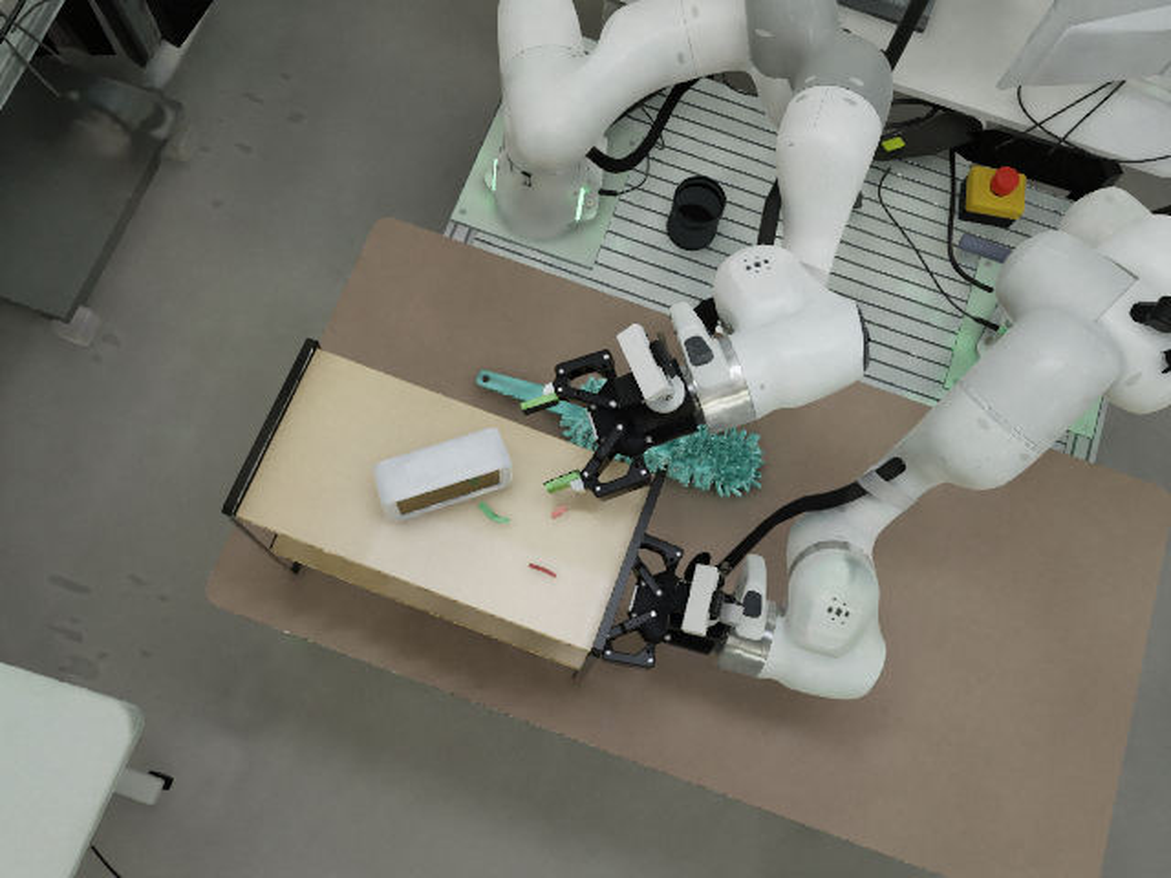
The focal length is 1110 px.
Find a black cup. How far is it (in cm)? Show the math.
Location: (696, 202)
Opposite edges: (683, 248), (707, 177)
Size in the image = √((707 - 683)² + (248 - 177)²) = 75 px
Real size ≈ 11.9 cm
Distance from the camera = focal length · real size / size in the image = 1110 · 11.9 / 75 = 176.1 cm
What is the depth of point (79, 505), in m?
2.335
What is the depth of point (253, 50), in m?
2.677
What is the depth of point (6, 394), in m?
2.397
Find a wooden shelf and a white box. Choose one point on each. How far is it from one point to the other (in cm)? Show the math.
Wooden shelf: at (311, 450), depth ≈ 116.1 cm
White box: at (460, 463), depth ≈ 109.2 cm
Difference in the image plane ≈ 16.3 cm
Depth difference = 116.1 - 109.2 = 6.9 cm
Total distance = √(difference in the image plane² + depth difference²) = √(16.3² + 6.9²) = 17.7 cm
